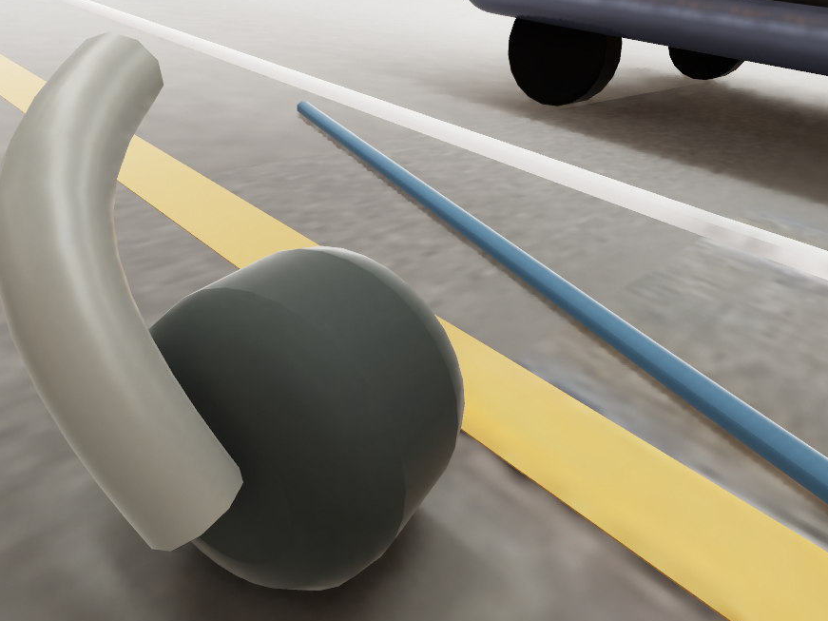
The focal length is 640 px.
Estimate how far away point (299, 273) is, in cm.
14.3
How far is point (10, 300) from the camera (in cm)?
10.6
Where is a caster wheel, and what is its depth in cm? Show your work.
Pixel: (311, 436)
Endpoints: (1, 165), (403, 527)
Size in pixels = sqrt((403 - 1)**2 + (527 - 165)**2) = 541 px
True size ~ 10.2 cm
Depth = focal length * true size / size in pixels = 640 * 10.2 / 541 = 12.1 cm
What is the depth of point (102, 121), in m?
0.127
